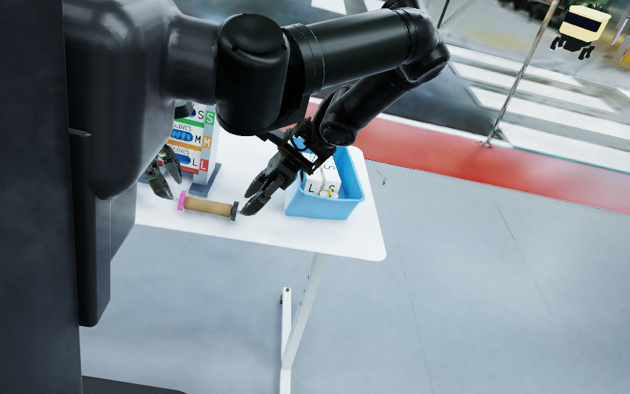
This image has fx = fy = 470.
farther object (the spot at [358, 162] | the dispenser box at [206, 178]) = The spot at [358, 162].
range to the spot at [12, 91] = 36.0 cm.
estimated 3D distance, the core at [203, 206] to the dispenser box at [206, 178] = 11.5 cm.
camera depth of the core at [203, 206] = 113.0 cm.
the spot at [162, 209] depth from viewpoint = 113.4 cm.
